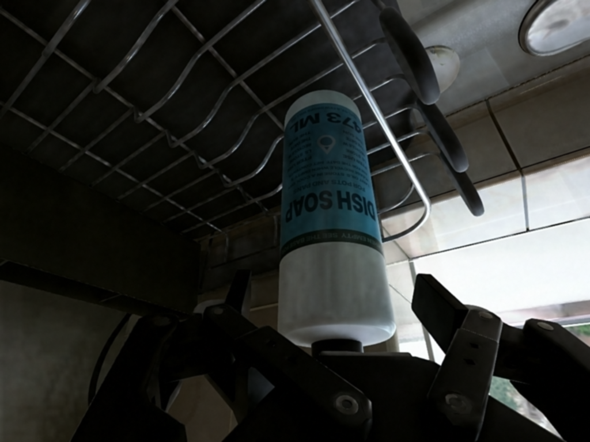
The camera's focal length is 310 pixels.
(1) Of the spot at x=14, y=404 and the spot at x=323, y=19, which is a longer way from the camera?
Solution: the spot at x=14, y=404
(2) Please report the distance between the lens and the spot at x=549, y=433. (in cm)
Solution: 7.3 centimetres
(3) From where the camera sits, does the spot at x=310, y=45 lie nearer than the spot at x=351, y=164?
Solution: no
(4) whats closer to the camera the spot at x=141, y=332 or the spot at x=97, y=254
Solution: the spot at x=141, y=332
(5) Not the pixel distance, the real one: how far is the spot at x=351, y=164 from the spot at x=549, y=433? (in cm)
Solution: 14.9 centimetres
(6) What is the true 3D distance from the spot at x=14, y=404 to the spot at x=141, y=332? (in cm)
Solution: 40.1 centimetres
